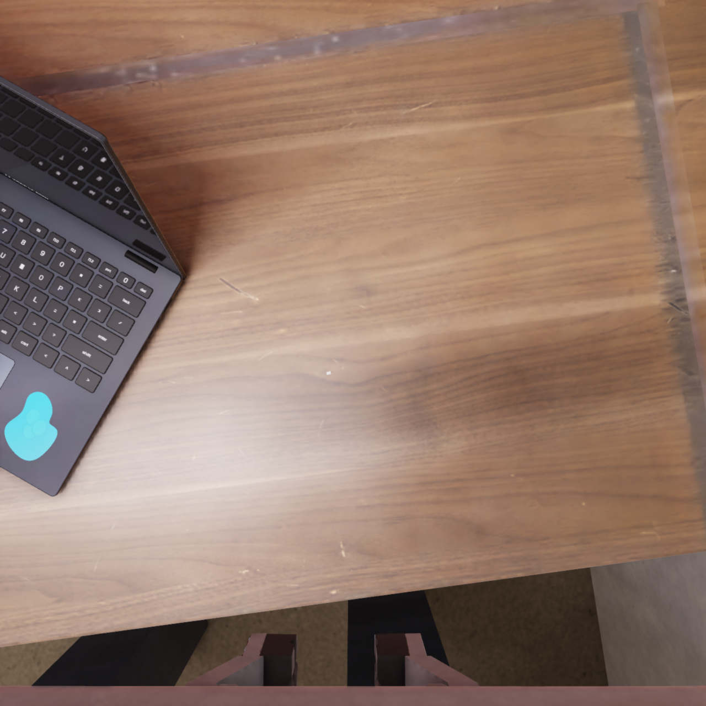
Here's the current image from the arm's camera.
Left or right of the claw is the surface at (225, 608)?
left
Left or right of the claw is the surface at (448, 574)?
right
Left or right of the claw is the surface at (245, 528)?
left
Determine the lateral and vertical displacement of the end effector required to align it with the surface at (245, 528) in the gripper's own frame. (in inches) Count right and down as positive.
[-3.4, 1.5]
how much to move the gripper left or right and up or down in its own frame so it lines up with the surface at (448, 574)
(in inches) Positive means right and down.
[3.4, 3.1]
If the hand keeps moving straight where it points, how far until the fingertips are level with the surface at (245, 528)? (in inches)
11.6
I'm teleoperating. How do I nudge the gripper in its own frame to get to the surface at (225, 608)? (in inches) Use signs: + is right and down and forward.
[-4.0, 4.2, 11.6]
